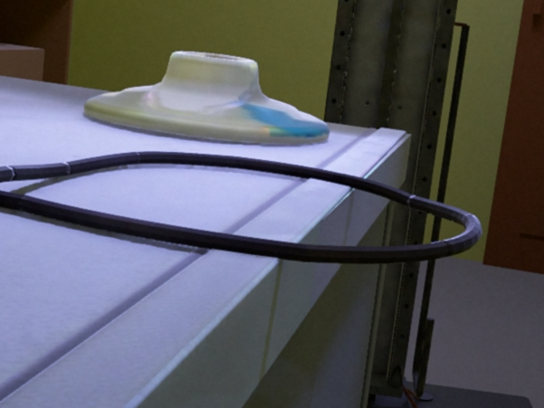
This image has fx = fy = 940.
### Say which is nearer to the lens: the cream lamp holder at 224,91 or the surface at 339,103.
the cream lamp holder at 224,91

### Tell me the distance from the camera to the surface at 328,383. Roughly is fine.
0.35 m

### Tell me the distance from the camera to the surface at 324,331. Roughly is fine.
0.32 m

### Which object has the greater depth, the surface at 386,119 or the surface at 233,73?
the surface at 386,119

